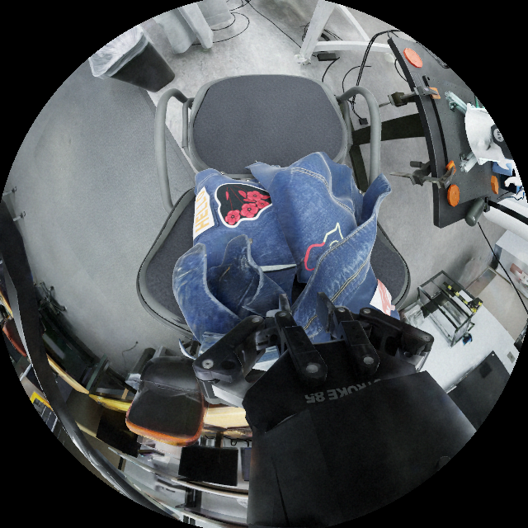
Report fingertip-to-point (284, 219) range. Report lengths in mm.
131
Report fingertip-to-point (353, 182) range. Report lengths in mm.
293
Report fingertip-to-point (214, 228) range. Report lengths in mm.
174
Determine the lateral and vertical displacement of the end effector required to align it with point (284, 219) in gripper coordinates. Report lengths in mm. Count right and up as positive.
-7, 76
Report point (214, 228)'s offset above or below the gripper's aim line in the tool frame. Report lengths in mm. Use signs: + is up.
63
